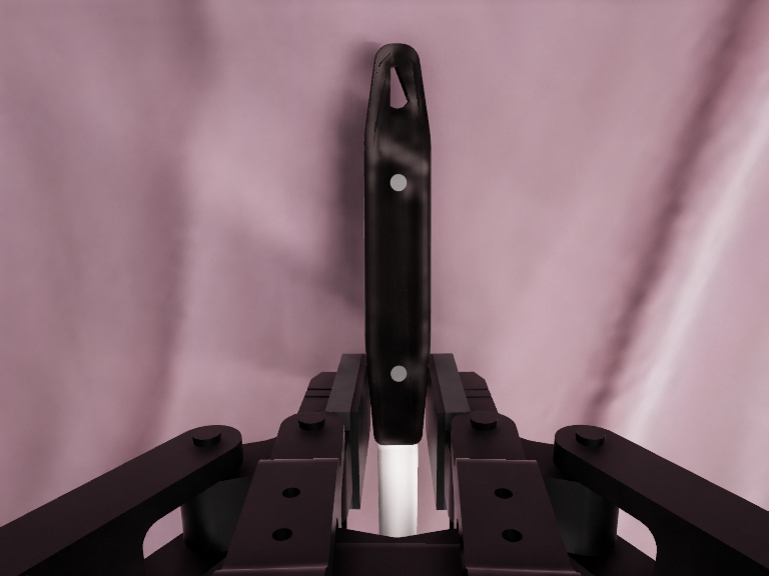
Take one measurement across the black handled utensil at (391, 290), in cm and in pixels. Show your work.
Real span ≈ 1.6 cm
Endpoints: (364, 290), (431, 290)
Span in the image = 431 - 364 = 67 px
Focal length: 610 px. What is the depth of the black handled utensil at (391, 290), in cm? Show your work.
Depth = focal length · real span / span in the image = 610 · 1.6 / 67 = 14.6 cm
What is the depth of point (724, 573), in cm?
8.1
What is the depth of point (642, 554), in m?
0.107
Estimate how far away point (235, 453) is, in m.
0.107
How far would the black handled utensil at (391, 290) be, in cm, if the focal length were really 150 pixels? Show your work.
Depth = focal length · real span / span in the image = 150 · 1.6 / 67 = 3.6 cm
